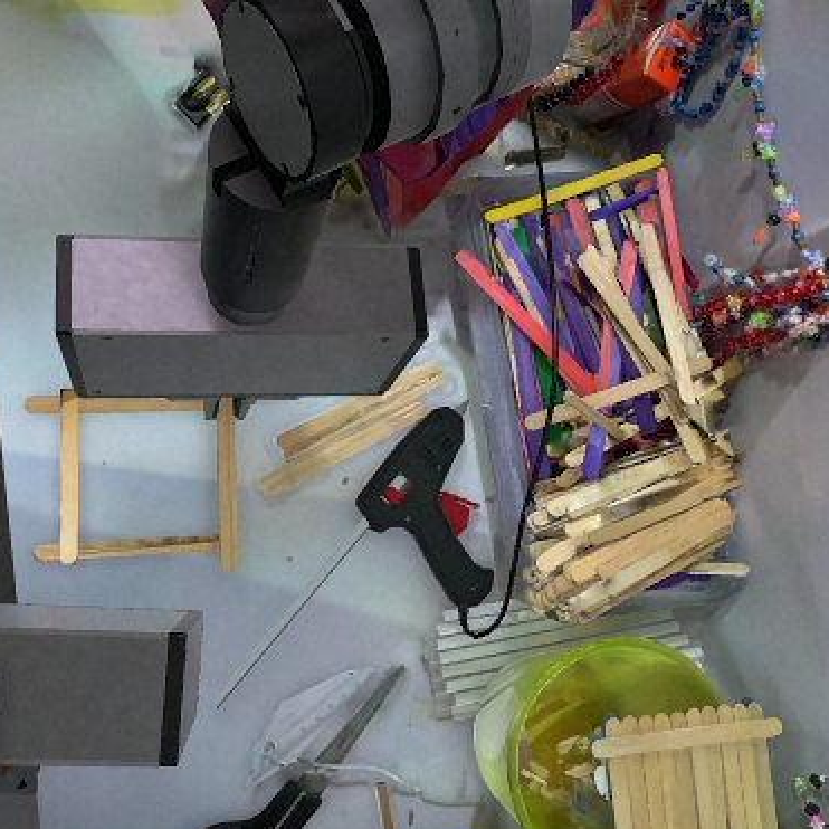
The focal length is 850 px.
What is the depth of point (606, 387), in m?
0.529
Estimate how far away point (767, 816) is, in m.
0.492
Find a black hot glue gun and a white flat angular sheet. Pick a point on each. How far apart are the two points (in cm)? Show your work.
Black hot glue gun: pixel (434, 448), depth ≈ 55.8 cm
White flat angular sheet: pixel (293, 722), depth ≈ 53.4 cm
Gap in the image plane ≈ 19.3 cm
Depth gap = 55.8 − 53.4 = 2.4 cm
Total distance = √(gap in the image plane² + depth gap²) = √(19.3² + 2.4²) = 19.4 cm
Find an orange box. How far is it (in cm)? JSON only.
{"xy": [637, 86], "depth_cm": 56.3}
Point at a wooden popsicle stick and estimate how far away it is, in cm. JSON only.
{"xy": [229, 479], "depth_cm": 50.6}
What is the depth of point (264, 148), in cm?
25.0
